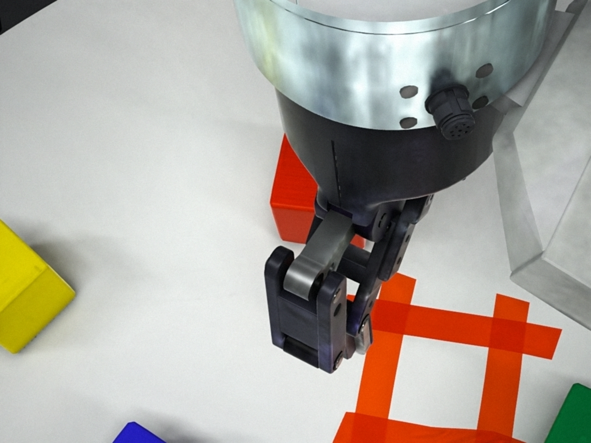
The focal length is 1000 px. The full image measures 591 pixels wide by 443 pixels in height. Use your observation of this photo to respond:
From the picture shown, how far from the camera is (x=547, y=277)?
0.24 meters

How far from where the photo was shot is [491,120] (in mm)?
287

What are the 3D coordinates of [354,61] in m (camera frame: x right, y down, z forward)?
(0.014, -0.038, 0.233)

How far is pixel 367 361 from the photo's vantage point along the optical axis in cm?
54.4

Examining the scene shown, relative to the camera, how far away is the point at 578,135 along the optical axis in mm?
249

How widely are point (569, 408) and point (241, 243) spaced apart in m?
0.21

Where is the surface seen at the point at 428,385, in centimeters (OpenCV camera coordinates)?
(7.2, 8.8, 53.5)

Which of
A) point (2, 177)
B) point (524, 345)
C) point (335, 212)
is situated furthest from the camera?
point (2, 177)

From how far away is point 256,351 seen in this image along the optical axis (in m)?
0.55

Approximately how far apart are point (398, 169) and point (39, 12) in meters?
0.45

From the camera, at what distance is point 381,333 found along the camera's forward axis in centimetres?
55.0

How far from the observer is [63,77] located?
64.7 centimetres

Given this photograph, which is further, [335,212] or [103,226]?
[103,226]

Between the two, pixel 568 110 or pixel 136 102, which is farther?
pixel 136 102

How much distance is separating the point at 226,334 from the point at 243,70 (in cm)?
17.6

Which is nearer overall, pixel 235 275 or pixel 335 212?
pixel 335 212

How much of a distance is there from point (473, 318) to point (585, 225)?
1.037 ft

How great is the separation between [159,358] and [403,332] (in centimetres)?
13.7

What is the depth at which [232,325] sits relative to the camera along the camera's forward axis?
562mm

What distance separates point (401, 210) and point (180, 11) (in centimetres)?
35.8

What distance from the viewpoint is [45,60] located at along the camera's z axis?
65.4 centimetres

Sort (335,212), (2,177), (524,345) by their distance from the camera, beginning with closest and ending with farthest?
(335,212) < (524,345) < (2,177)

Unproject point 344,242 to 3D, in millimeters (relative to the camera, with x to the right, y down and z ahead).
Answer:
(16, 7, 324)
